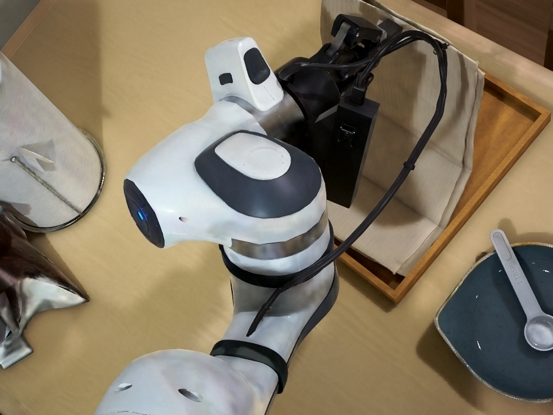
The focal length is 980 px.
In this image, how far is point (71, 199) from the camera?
1.280 metres

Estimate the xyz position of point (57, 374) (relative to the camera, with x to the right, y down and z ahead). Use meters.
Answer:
(-0.281, 0.214, 1.254)

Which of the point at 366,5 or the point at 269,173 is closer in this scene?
the point at 269,173

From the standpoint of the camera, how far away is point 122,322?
1.257 metres

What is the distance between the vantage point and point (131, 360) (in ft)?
4.057

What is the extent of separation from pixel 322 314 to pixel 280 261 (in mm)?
88

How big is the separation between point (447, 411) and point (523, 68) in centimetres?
44.7

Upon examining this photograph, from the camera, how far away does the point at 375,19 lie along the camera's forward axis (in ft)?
3.420

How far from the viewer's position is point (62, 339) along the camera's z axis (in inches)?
49.95

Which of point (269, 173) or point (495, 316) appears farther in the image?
point (495, 316)

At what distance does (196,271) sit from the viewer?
1257 mm

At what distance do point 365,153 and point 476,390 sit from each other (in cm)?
37.5

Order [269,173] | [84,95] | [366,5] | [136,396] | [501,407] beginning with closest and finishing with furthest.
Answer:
[136,396] < [269,173] < [366,5] < [501,407] < [84,95]

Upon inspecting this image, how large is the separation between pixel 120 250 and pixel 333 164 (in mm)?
468

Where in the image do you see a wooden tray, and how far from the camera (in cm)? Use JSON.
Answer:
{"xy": [374, 281], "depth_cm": 117.2}

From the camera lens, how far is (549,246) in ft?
3.697

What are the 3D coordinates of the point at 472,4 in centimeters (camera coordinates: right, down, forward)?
(31.9, -32.9, 158.5)

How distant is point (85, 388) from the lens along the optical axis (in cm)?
123.8

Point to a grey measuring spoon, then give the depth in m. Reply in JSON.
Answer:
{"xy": [541, 335], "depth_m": 1.120}
